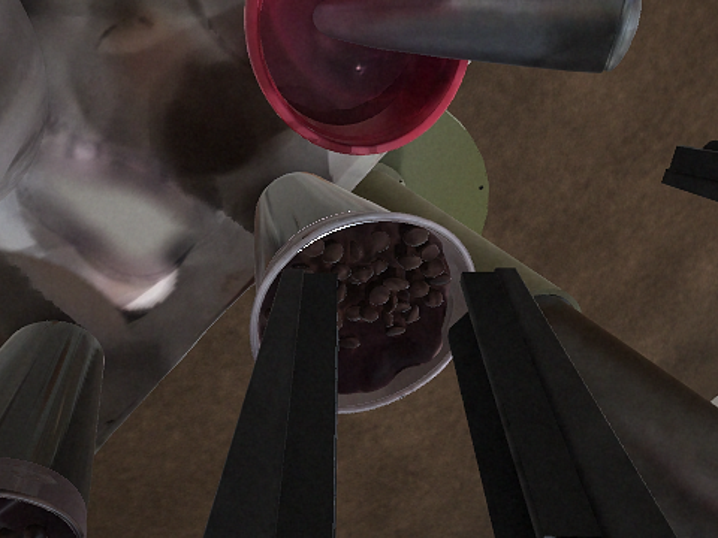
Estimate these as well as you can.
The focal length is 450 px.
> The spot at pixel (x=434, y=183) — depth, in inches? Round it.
About 43 inches.
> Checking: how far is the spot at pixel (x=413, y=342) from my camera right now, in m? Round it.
About 0.20 meters.
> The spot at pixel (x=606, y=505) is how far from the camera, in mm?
About 61 millimeters.
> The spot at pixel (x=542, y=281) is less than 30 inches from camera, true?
Yes.
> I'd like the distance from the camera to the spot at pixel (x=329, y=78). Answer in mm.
About 225 millimeters.
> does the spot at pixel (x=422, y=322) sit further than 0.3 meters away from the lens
No.
